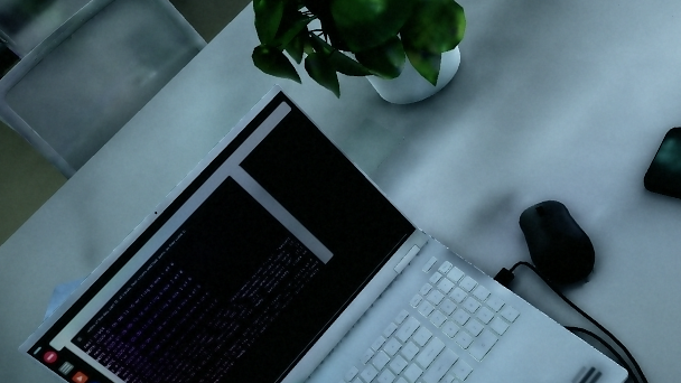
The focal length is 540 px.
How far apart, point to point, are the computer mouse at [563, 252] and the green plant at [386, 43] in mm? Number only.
288

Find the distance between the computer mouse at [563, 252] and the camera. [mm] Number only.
527

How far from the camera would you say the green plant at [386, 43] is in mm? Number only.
604

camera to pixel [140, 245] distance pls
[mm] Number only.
526

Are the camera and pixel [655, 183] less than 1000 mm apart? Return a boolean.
True

